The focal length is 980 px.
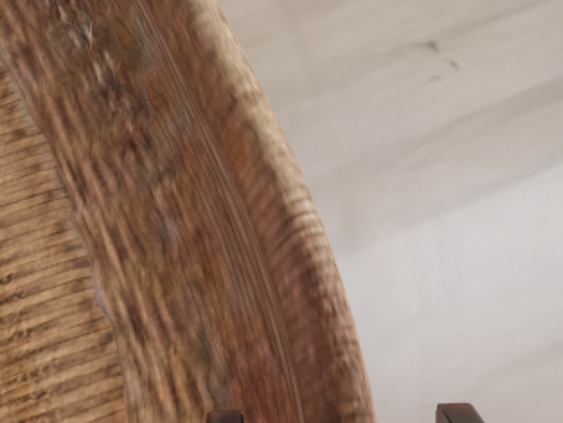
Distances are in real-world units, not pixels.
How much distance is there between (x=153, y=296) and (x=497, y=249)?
10.1 centimetres

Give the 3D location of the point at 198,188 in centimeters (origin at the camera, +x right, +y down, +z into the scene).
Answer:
(-2.1, -0.6, 24.9)

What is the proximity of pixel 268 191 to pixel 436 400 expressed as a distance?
9.4 centimetres

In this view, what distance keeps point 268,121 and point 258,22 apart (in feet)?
0.351

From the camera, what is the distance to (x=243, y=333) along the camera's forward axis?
0.785 ft

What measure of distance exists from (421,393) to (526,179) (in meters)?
0.072

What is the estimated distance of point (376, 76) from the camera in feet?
1.000

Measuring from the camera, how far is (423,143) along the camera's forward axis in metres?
0.298

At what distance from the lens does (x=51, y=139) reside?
278mm

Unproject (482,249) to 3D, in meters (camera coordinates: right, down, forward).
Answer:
(0.057, 0.011, 0.288)

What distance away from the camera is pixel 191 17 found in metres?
0.219

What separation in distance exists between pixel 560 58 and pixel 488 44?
22 mm

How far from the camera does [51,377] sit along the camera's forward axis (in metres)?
0.251

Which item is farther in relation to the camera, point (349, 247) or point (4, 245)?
point (349, 247)

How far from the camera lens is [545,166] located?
0.979ft

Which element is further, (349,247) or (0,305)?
(349,247)

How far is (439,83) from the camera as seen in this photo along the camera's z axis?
1.002ft

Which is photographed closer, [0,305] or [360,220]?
[0,305]

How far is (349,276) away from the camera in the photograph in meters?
0.282

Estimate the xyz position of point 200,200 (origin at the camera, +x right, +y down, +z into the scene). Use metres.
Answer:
(-0.021, -0.003, 0.249)
